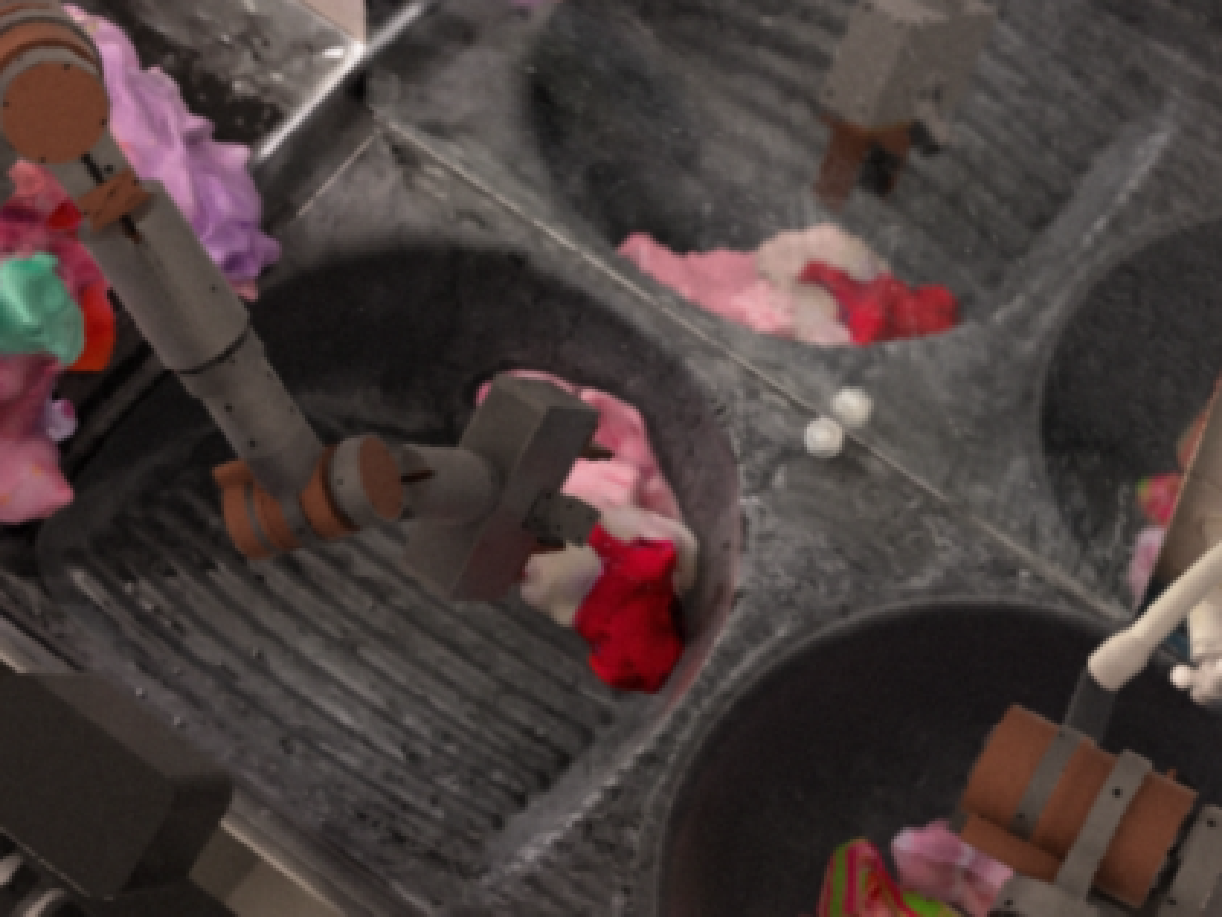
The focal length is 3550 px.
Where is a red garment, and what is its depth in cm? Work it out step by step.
Position in the image: (637, 628)
Endpoints: (623, 690), (642, 546)
Size in pixels = sqrt((642 - 623)^2 + (690 - 546)^2) = 145 px
Physical size: about 10.2 cm
Depth = focal length * physical size / size in pixels = 3550 * 10.2 / 145 = 249.7 cm
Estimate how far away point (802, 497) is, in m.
2.449
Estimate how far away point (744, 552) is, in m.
2.423
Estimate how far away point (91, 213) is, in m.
2.037
